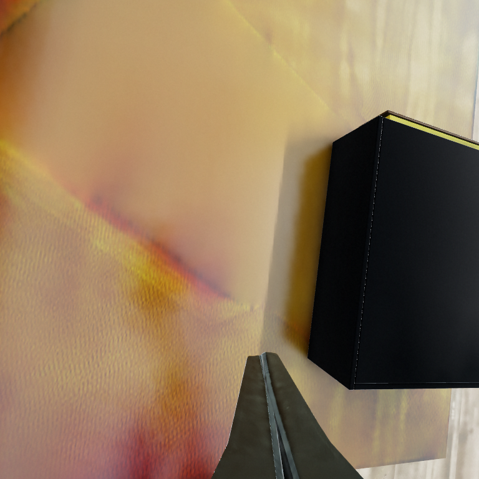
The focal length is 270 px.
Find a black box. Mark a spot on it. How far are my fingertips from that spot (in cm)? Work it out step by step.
Where the fingertips would meet: pixel (261, 367), depth ~ 8.4 cm
Black box: pixel (448, 273), depth ~ 26.3 cm
Forward = object depth - fingertip depth = 26.3 - 8.4 = 17.9 cm
Right of the fingertips ~ 20.1 cm
Down from the fingertips ~ -0.7 cm
Total distance = sqrt(forward**2 + right**2 + down**2) = sqrt(17.9**2 + 20.1**2 + (-0.7)**2) = 26.9 cm
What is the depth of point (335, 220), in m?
0.280
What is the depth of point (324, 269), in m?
0.286
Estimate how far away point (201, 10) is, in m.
0.265
